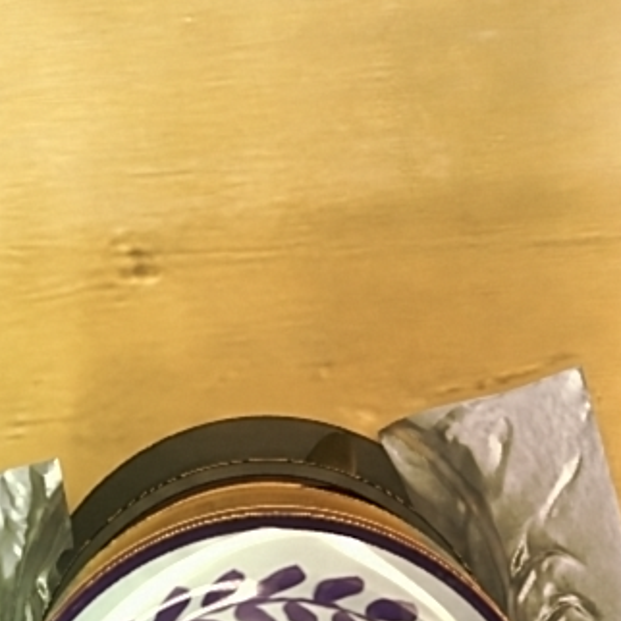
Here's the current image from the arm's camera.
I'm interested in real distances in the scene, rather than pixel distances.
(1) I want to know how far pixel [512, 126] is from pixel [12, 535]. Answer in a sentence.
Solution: distance from pixel [512, 126] to pixel [12, 535] is roughly 14.4 centimeters
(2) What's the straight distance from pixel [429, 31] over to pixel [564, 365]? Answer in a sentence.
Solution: The distance from pixel [429, 31] to pixel [564, 365] is 8.2 centimeters.
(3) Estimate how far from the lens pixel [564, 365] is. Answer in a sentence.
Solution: Looking through the camera, pixel [564, 365] is about 27.7 centimeters away.
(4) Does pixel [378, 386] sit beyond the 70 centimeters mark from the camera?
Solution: No
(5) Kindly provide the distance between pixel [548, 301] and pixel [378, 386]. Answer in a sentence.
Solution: Pixel [548, 301] and pixel [378, 386] sit about 4.3 centimeters from each other.
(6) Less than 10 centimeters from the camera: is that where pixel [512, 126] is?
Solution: No
